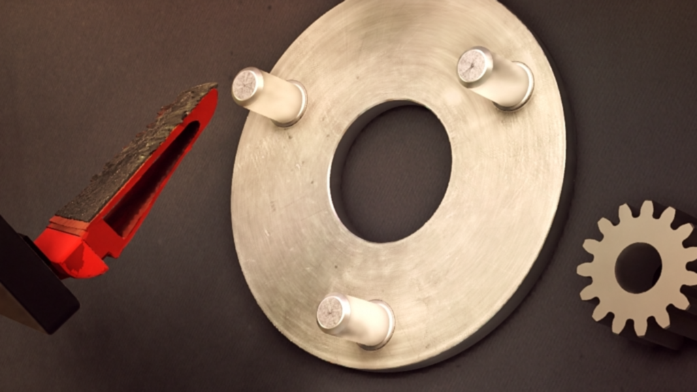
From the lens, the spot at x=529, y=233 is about 64.3 cm away.
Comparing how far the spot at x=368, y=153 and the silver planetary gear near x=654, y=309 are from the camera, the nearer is the silver planetary gear near x=654, y=309.
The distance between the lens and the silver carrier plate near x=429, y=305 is 66.0 cm.
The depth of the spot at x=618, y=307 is 60.0 cm.
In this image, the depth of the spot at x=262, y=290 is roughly 70.1 cm.
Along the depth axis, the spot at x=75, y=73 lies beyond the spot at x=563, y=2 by 12.5 cm.
